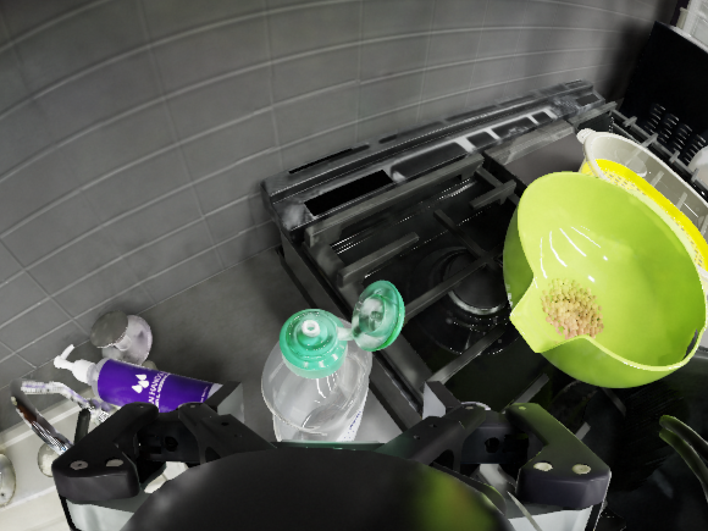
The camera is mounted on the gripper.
Depth reading at the spot at (658, 101)? -> 59.3 cm
I need to know which is nearer the camera, the clear dish soap bottle seen at (324, 377) or the stove grate seen at (339, 283). -> The clear dish soap bottle
Need depth of the green colander bowl seen at (628, 255) from the camera. -> 29.3 cm
What's the camera depth reading for the lentils seen at (575, 303)? -> 29.2 cm
